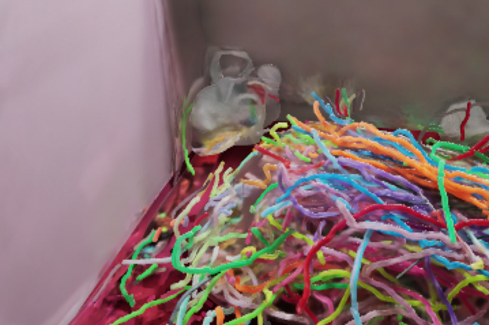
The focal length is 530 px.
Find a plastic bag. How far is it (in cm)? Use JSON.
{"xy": [232, 120], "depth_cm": 83.2}
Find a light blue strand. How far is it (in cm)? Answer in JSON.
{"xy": [361, 249], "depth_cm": 51.9}
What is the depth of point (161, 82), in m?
0.79
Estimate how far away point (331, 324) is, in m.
0.56
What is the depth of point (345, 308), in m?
0.56
